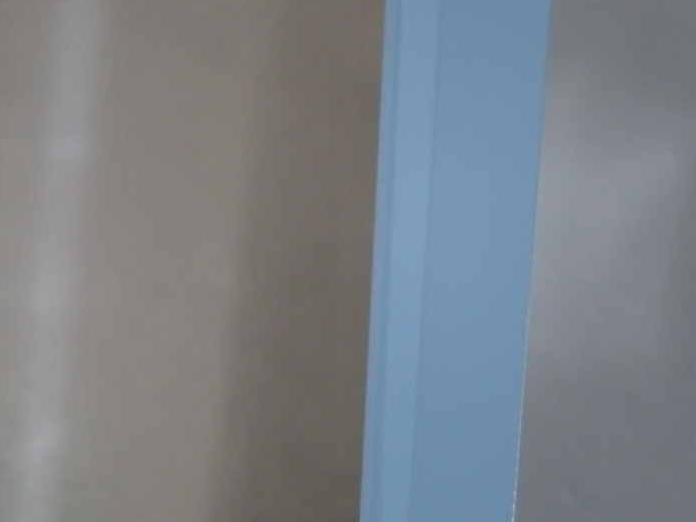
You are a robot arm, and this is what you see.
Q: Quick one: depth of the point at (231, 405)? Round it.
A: It's about 10 centimetres away.
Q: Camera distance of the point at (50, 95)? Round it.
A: About 9 centimetres from the camera.
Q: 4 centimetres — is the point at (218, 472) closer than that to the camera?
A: no
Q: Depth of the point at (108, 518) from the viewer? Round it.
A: Maybe 10 centimetres.
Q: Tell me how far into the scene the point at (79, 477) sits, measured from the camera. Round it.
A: The depth is 10 centimetres.
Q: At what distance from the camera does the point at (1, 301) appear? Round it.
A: I'd say 9 centimetres.
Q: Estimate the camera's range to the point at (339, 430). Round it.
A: 10 centimetres, roughly.
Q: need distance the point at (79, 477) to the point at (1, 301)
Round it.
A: Just about 2 centimetres.
